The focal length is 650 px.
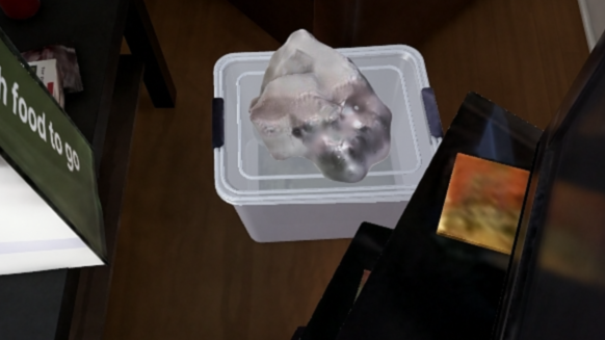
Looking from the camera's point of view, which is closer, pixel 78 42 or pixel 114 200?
pixel 78 42

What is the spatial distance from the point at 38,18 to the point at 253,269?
0.67 metres

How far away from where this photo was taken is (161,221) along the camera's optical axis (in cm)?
149.8

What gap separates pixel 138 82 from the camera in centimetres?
145.2

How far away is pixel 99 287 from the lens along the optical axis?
4.033 feet

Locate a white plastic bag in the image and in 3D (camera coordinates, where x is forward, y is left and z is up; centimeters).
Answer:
[318, 90], at (119.5, -2.9, 14.5)

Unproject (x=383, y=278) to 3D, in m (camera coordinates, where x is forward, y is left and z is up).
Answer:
(0.829, -0.102, -0.137)

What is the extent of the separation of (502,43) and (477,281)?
1.08 m

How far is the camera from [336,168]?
46.40 inches

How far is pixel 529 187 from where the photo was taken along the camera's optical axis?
2.730ft

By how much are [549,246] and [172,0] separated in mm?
1432

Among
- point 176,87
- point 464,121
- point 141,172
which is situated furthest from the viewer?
point 176,87

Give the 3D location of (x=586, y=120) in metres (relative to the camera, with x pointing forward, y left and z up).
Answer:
(0.674, -0.295, 0.052)

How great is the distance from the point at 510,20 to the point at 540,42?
0.334 feet

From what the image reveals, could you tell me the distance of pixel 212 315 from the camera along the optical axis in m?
1.39

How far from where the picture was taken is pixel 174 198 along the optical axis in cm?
152.7

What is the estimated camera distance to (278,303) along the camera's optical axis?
1400 millimetres

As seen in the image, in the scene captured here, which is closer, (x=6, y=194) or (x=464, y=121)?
(x=6, y=194)
